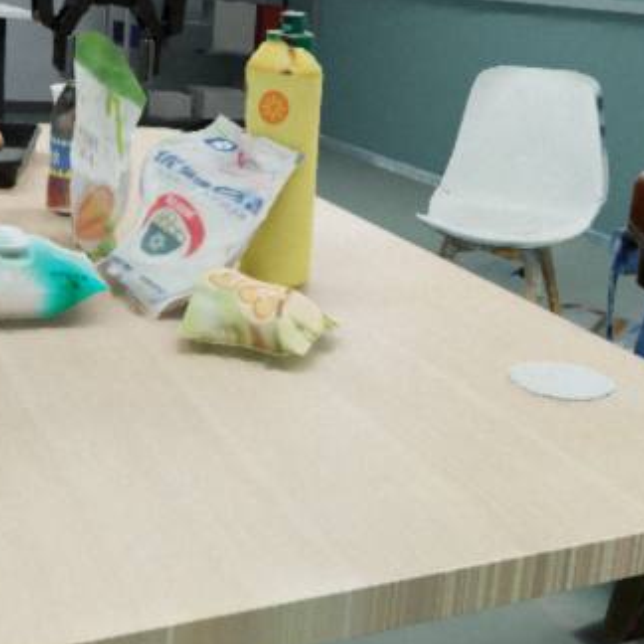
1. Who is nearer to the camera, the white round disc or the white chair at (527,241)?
white round disc
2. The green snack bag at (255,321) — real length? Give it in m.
0.111
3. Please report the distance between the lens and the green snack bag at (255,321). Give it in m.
0.754
